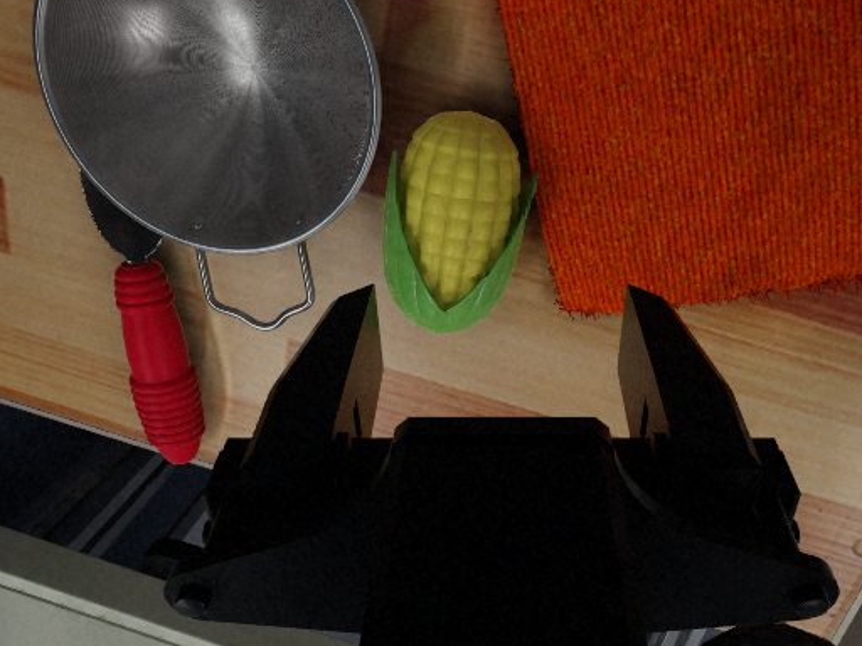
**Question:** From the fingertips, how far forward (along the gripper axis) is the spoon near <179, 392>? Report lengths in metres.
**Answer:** about 0.064m

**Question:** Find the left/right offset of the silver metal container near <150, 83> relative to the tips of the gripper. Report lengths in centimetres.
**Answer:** 10.8cm to the left

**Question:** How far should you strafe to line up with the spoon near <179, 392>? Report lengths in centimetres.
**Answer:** 11.5cm to the left

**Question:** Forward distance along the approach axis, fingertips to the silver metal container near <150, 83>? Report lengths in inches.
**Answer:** about 3.4in

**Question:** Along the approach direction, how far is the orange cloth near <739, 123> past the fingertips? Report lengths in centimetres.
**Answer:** about 5.7cm

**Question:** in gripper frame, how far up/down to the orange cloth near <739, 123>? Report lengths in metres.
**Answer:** 0.029m up

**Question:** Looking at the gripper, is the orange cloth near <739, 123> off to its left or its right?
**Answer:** right

